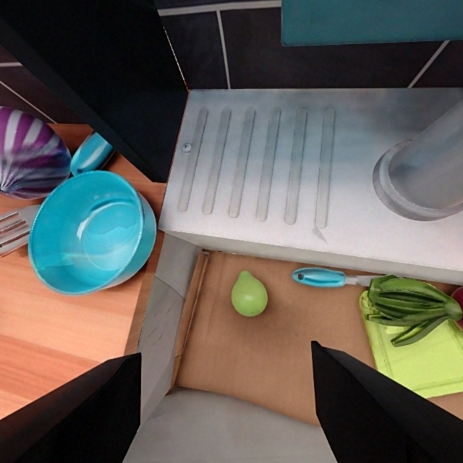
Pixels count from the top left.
Q1. In the end effector frame, what up/down move lines me up with the blue bowl at (x=79, y=227), in mm?
A1. up: 56 millimetres

Q2. To point the jaws dead-on at the point at (x=303, y=419), how much should they move horizontally and vertically in the gripper's own frame, in mm?
A2. right: 68 millimetres; down: 121 millimetres

Q3. How far does the TCP still need to travel forward to reach the level of the blue bowl at (x=79, y=227), in mm?
A3. about 71 millimetres

Q4. In the image from the wrist camera, what shift lines the gripper up on the utensil at (x=320, y=275), in mm?
A4. right: 90 millimetres; up: 13 millimetres

